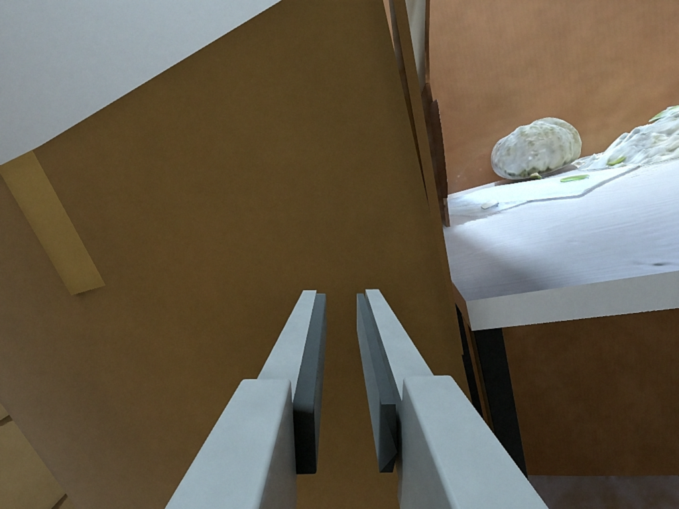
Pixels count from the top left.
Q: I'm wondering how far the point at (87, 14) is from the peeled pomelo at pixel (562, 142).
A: Roughly 45.0 inches.
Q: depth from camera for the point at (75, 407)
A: Roughly 9.3 inches.
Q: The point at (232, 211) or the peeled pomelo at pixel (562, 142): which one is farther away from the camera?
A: The peeled pomelo at pixel (562, 142) is deeper.
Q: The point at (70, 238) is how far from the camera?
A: Maybe 6.7 inches.
